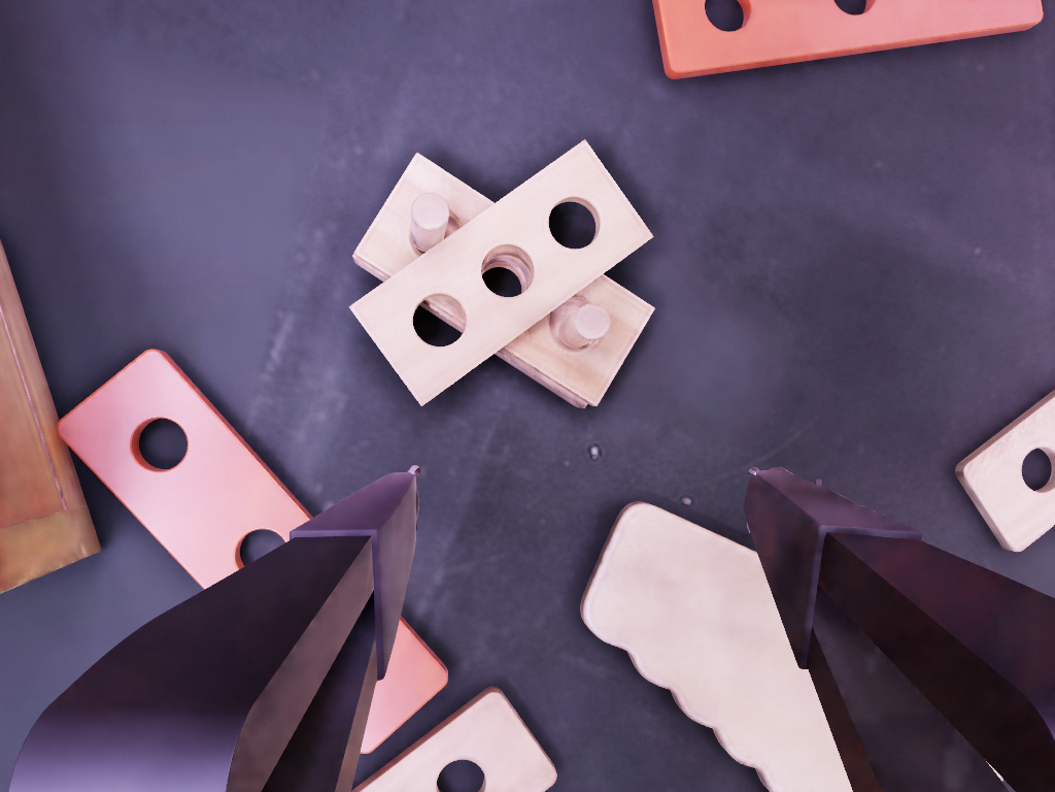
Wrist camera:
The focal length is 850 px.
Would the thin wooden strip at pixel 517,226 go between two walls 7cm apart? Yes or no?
yes
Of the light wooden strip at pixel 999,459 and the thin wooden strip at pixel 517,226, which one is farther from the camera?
the light wooden strip
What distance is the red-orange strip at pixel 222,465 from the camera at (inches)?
8.1in
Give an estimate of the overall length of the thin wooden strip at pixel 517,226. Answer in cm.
6.9cm
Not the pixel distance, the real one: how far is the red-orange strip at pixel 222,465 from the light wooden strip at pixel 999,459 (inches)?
8.1in
